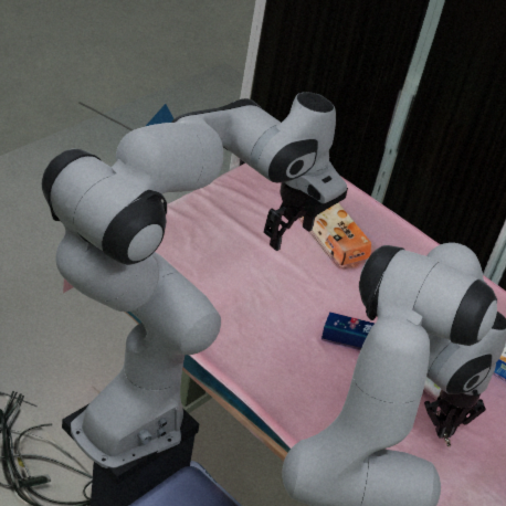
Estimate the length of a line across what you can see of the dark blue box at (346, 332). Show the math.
Real span ≈ 6.2 cm
Edges: (344, 343), (351, 317)
Apparent span = √((351 - 344)² + (343 - 317)²) = 27 px
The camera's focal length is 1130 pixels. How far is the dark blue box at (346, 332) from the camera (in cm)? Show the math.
Depth = focal length · real span / apparent span = 1130 · 6.2 / 27 = 259.5 cm
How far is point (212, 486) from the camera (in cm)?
214.9
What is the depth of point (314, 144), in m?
2.02
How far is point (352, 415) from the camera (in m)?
1.73
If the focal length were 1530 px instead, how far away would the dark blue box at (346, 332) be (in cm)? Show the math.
Depth = focal length · real span / apparent span = 1530 · 6.2 / 27 = 351.3 cm
